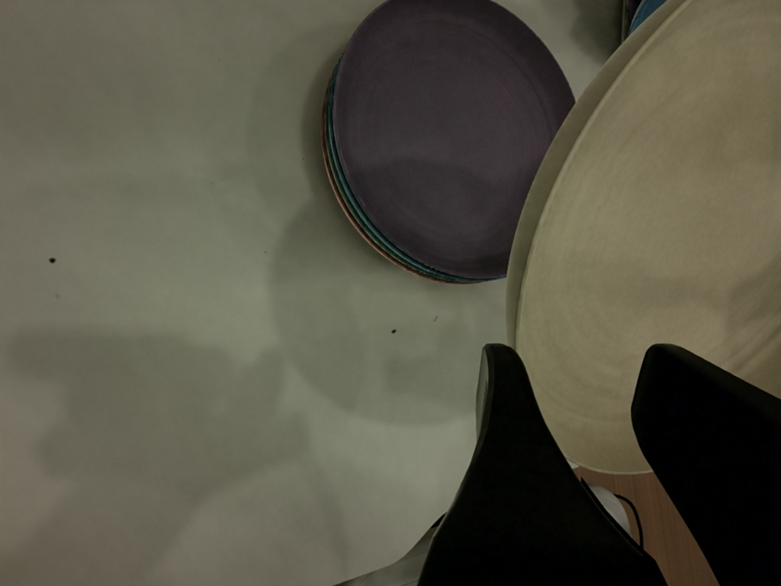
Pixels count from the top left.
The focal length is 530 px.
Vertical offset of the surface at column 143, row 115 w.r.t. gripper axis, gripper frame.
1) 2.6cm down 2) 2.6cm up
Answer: 2
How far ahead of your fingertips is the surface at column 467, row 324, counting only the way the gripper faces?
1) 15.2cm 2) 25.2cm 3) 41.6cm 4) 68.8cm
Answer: 2
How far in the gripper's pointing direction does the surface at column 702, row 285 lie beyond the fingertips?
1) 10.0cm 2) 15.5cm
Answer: 1
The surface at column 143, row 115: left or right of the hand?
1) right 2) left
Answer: 2
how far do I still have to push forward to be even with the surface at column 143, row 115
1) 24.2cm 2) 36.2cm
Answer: 1
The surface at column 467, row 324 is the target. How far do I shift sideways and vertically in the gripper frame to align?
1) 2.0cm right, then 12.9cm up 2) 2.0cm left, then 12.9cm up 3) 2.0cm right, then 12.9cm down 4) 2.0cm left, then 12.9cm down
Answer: 3
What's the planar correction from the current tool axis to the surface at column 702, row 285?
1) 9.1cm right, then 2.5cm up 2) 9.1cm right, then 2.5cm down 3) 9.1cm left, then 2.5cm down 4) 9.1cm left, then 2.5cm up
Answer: 2
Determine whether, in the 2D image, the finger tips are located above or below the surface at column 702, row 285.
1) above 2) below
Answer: 2
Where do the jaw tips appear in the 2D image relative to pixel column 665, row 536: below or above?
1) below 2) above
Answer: 2
